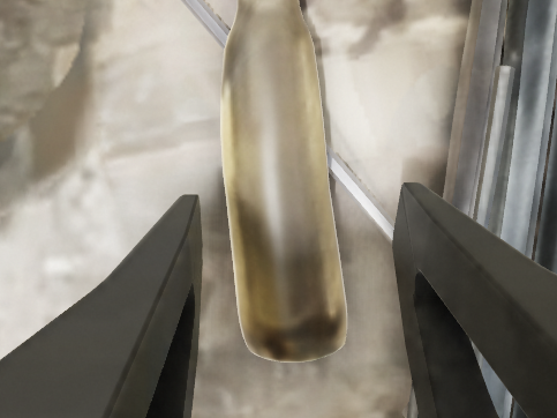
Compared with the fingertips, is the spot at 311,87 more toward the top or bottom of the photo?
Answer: Top
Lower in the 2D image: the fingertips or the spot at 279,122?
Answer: The fingertips
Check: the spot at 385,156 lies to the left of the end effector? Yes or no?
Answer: No
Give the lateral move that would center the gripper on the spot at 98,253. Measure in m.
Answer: 0.041 left
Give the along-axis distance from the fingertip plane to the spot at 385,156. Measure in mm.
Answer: 20
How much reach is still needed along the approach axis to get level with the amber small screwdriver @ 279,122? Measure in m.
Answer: 0.010
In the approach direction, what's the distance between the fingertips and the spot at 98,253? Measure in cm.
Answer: 1.6
